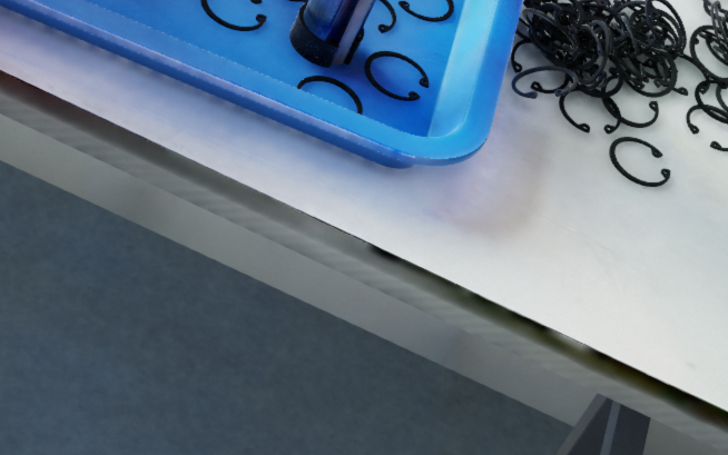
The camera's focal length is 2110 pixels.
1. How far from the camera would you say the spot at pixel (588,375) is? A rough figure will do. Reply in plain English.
In camera coordinates, the spot at pixel (588,375) has a depth of 104cm.
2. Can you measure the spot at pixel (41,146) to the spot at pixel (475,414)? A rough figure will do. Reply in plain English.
Taking depth into account, the spot at pixel (41,146) and the spot at pixel (475,414) are 48cm apart.
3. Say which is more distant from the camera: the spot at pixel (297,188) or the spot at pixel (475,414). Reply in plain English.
Of the two, the spot at pixel (297,188) and the spot at pixel (475,414), the farther is the spot at pixel (475,414).
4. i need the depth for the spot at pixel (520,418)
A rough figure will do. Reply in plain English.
Looking through the camera, the spot at pixel (520,418) is about 203cm away.
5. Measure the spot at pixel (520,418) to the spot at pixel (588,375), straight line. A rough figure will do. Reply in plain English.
distance from the spot at pixel (520,418) to the spot at pixel (588,375) is roughly 99cm
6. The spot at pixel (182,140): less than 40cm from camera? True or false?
False.
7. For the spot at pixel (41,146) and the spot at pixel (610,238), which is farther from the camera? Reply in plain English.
Between the spot at pixel (610,238) and the spot at pixel (41,146), the one that lies farther from the camera is the spot at pixel (41,146).
